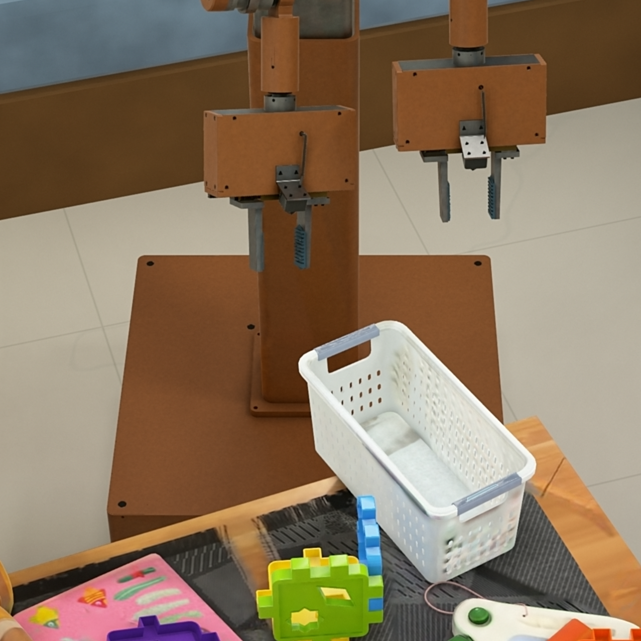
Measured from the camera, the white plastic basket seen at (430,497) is 2.15 meters away.
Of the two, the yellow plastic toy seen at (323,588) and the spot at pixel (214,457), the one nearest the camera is the yellow plastic toy seen at (323,588).
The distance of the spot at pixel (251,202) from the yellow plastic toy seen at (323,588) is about 0.41 meters.
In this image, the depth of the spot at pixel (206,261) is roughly 3.18 meters.
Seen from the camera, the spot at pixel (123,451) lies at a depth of 2.87 meters.
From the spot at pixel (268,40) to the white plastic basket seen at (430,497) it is 0.52 meters.
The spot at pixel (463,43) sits 2.08 meters from the camera.
